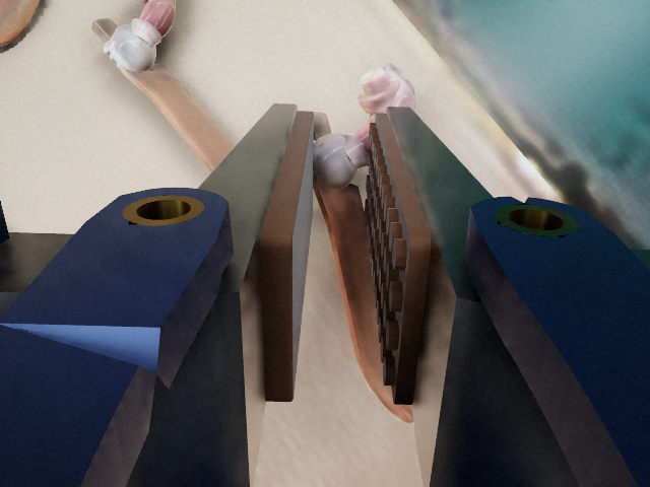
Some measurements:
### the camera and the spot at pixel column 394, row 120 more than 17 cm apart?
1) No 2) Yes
1)

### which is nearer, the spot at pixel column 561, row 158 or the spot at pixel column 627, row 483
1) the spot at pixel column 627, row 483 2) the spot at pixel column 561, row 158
1)

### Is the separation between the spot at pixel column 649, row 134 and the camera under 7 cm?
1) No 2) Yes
1)

